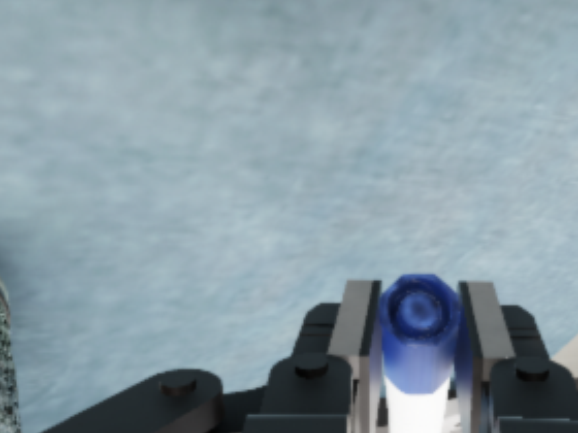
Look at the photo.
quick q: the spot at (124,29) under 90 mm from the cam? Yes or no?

No

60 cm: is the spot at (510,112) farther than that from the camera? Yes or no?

No

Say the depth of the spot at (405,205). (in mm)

Roughly 293 mm

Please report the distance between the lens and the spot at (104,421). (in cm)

Roughly 10.7 cm

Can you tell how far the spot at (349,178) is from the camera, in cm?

Roughly 27.2 cm

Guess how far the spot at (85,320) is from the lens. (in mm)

Roughly 292 mm

